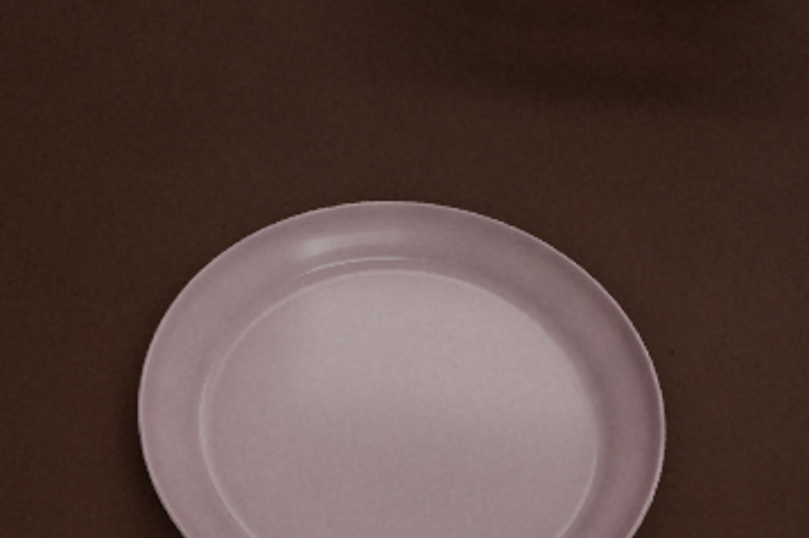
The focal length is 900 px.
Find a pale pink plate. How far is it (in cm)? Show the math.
Position in the image: (351, 358)
Edge pixels: (137, 421), (664, 421)
Size in pixels = 664 − 137 = 527 px
Real size ≈ 19.0 cm
Depth = focal length × real size / size in pixels = 900 × 19.0 / 527 = 32.4 cm
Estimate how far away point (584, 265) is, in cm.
40.3
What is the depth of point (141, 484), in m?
0.324
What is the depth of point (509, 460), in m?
0.336
